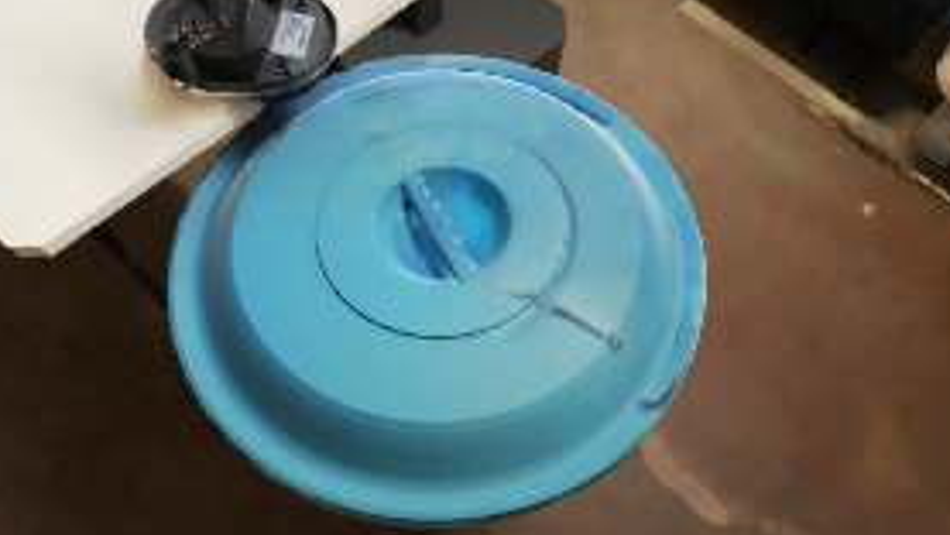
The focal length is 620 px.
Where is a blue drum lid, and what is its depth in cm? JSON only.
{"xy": [430, 354], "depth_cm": 58.0}
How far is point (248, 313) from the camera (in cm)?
58.8
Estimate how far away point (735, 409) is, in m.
1.490
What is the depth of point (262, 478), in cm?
132.4
